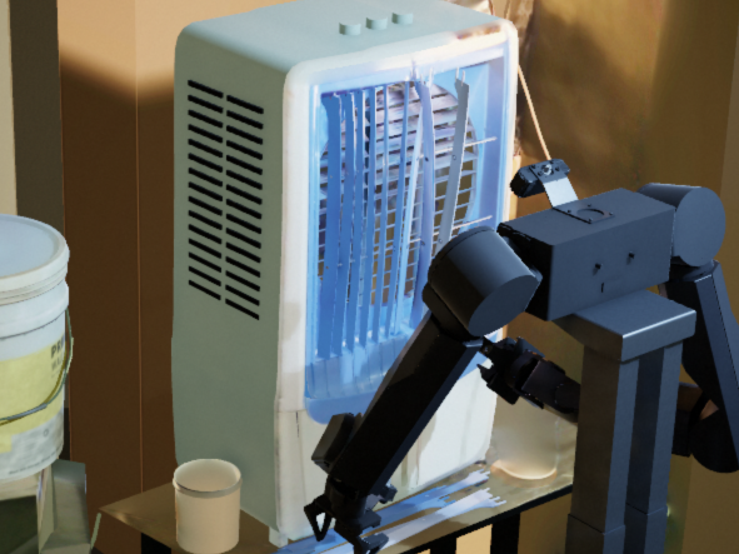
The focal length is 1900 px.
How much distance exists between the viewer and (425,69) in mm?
3165

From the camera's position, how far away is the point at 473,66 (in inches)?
130.31

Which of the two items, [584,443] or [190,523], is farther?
[190,523]

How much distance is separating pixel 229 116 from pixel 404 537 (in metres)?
0.820

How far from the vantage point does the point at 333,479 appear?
125.42 inches

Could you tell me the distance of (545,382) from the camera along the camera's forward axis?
3.134 meters

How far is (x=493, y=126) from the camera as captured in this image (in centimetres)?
336.3

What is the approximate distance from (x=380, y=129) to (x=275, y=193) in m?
0.244

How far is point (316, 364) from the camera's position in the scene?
321.7 cm

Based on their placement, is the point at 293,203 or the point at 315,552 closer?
the point at 293,203

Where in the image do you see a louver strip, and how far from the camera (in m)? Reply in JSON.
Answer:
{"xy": [449, 198], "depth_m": 3.264}

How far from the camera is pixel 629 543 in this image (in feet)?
9.479

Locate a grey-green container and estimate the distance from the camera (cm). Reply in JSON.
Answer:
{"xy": [69, 549], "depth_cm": 327.0}

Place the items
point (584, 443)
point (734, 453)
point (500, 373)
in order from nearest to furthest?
1. point (584, 443)
2. point (734, 453)
3. point (500, 373)

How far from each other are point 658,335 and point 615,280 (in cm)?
10.8

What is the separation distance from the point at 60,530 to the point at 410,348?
0.905 meters

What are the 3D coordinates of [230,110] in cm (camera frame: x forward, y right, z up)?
(313.6, -22.9, 27.4)

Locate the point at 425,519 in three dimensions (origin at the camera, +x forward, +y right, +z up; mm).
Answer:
(3437, 102, -439)

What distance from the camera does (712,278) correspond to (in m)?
2.897
